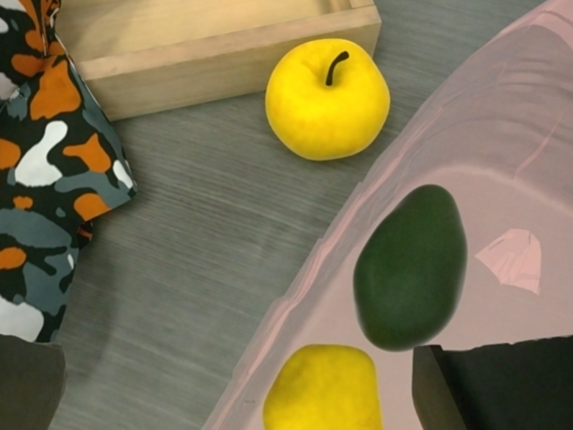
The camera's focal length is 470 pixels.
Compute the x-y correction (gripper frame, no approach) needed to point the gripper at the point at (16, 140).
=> left: 0.155 metres, down: 0.012 metres
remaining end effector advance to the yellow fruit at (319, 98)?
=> around 0.189 metres
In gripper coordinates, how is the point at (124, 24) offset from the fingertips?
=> left: 0.111 metres, up: 0.055 metres, forward: 0.316 metres
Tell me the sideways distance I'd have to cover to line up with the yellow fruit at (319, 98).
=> right: 0.036 metres
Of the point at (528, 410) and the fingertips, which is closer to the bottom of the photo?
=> the point at (528, 410)
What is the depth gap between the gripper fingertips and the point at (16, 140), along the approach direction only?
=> around 0.206 metres
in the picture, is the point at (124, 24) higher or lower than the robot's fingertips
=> higher
